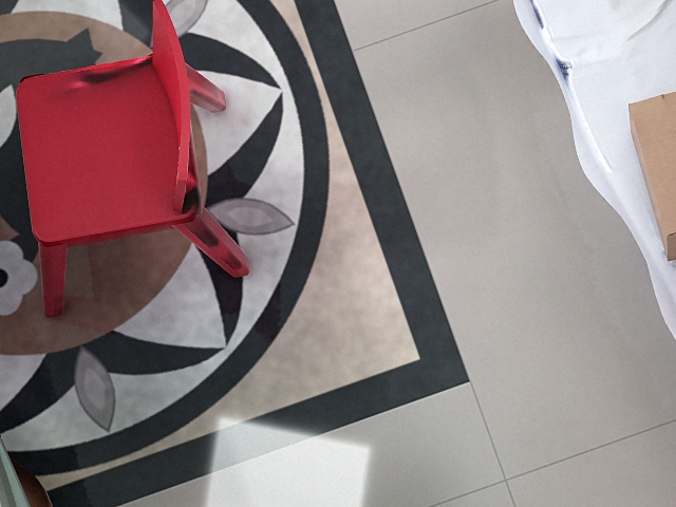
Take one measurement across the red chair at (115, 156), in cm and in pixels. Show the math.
True size ≈ 27.9 cm
Endpoints: (24, 170), (194, 145)
Size in pixels = √((194 − 24)² + (170 − 145)²) = 172 px
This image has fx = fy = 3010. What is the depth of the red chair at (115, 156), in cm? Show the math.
Distance = focal length × true size / size in pixels = 3010 × 27.9 / 172 = 488.2 cm
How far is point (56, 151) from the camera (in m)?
4.883
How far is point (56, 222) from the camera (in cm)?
484.9
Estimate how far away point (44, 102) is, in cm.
490.8
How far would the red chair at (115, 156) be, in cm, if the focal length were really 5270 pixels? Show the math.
Distance = focal length × true size / size in pixels = 5270 × 27.9 / 172 = 854.8 cm
